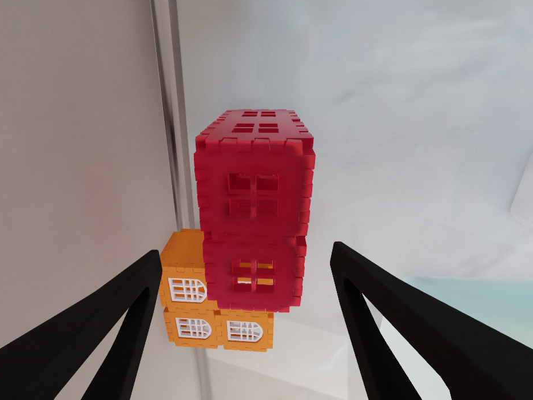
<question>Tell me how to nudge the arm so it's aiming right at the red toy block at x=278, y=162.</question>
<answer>14 mm right and 41 mm up.</answer>
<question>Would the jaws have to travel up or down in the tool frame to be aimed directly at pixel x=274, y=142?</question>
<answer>Up.</answer>
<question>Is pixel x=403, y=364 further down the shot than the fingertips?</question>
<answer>Yes.</answer>
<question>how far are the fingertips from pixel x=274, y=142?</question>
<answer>53 mm.</answer>
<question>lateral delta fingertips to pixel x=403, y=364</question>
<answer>140 mm right.</answer>
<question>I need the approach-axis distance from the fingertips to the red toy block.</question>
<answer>12 mm.</answer>
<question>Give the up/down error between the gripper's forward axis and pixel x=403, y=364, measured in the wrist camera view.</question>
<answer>166 mm down.</answer>
